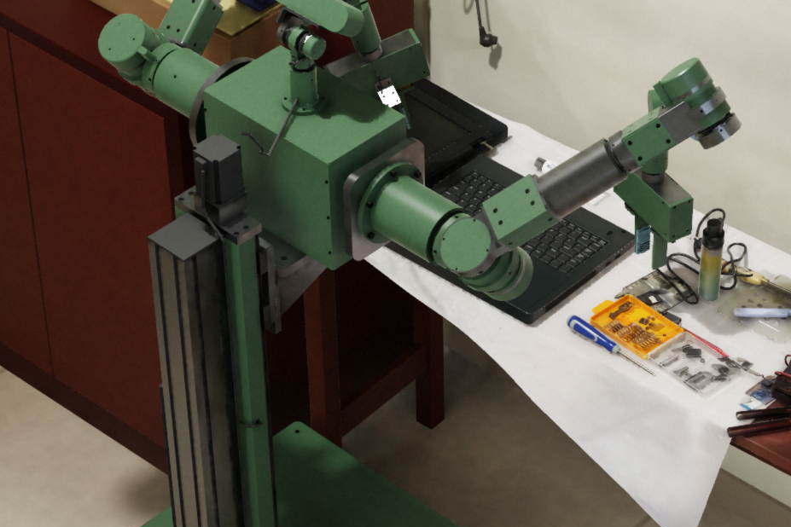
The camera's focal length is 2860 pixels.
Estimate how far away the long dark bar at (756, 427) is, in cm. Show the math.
Real span ≈ 9.9 cm
Edge pixels: (727, 432), (790, 422)
Span in pixels = sqrt((790 - 727)^2 + (432 - 422)^2) = 64 px
Distance from the camera = focal length * real span / span in pixels = 2860 * 9.9 / 64 = 442.4 cm
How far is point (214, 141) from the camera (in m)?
4.169
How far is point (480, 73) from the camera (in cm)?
511.6
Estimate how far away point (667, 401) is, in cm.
435.6
